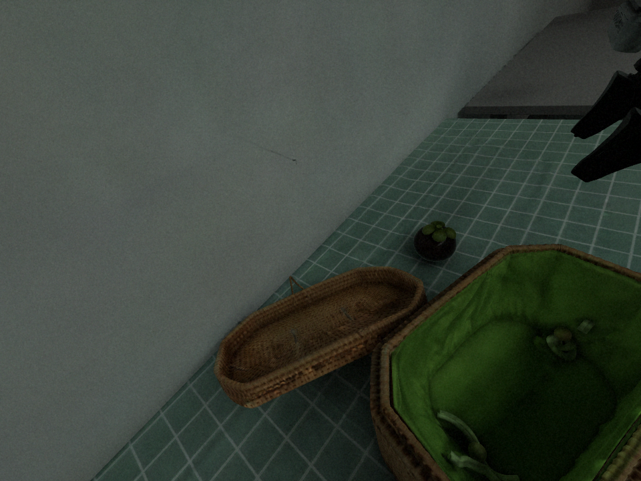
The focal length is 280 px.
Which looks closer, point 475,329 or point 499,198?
point 475,329

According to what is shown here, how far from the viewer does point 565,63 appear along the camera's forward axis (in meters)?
1.02

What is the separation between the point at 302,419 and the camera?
33.5cm

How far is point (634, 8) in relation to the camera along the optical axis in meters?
0.26

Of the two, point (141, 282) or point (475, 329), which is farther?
point (475, 329)

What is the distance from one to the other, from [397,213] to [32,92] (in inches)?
21.66

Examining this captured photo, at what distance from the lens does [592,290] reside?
0.29 metres

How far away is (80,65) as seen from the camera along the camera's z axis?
0.705 feet

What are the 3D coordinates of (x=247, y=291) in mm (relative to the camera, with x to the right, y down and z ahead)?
(-122, 82, 439)

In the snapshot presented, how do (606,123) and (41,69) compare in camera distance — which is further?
(606,123)

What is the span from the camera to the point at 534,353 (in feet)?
1.04

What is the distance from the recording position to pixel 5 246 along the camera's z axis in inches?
8.19

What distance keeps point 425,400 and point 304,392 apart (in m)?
0.15

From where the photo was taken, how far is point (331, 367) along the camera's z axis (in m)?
0.29

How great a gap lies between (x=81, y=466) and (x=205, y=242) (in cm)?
30.1

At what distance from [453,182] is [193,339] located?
597mm

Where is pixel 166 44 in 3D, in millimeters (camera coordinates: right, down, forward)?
(-153, -192, 259)
